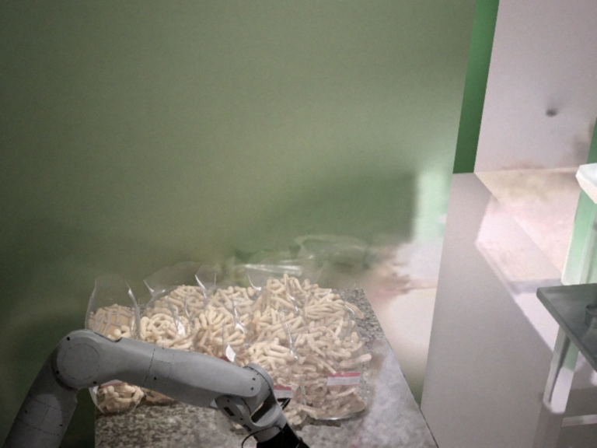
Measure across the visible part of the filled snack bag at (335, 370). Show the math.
Physical size ≈ 31.2 cm
Endpoints: (317, 308), (349, 417)
Size in pixels = √((349 − 317)² + (417 − 308)²) = 114 px
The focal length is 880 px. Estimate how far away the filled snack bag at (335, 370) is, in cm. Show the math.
Distance from the camera = focal length × physical size / size in pixels = 880 × 31.2 / 114 = 240.8 cm
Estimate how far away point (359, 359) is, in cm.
232.8
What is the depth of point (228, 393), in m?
1.629
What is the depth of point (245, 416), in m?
1.647
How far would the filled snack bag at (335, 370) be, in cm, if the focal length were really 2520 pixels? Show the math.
Distance from the camera = focal length × physical size / size in pixels = 2520 × 31.2 / 114 = 689.7 cm
